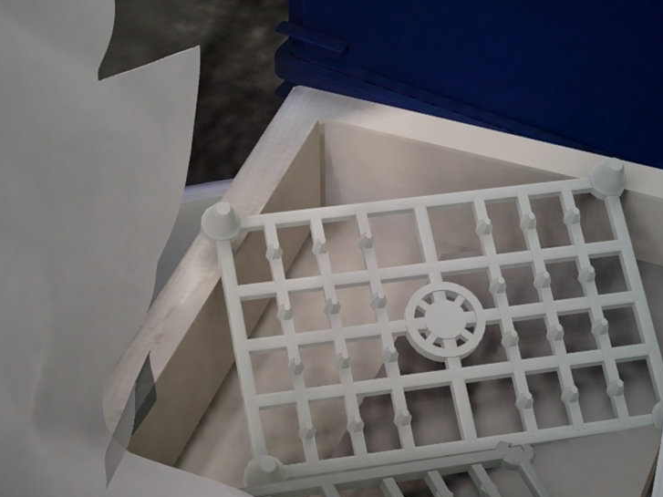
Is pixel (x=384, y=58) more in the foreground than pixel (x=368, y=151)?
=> no
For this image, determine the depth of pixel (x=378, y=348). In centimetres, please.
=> That's 42.4 centimeters.
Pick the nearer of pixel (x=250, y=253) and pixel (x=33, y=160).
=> Pixel (x=33, y=160), I think.
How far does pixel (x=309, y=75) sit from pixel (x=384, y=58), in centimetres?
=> Roughly 8.8 centimeters in a straight line.
